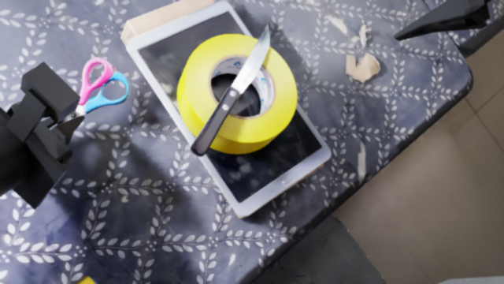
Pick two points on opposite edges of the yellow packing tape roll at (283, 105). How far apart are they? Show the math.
Actual size: about 12.2 cm
Edge pixels: (237, 153), (289, 68)
Apparent size = sqrt((289 - 237)^2 + (153 - 68)^2) = 100 px
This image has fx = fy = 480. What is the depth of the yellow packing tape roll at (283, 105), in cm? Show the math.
Depth = focal length * actual size / apparent size = 480 * 12.2 / 100 = 58.6 cm
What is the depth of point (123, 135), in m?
0.577
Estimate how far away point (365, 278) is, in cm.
114.2
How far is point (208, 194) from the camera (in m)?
0.590
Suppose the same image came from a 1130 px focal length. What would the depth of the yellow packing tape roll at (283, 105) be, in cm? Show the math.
Depth = focal length * actual size / apparent size = 1130 * 12.2 / 100 = 137.9 cm
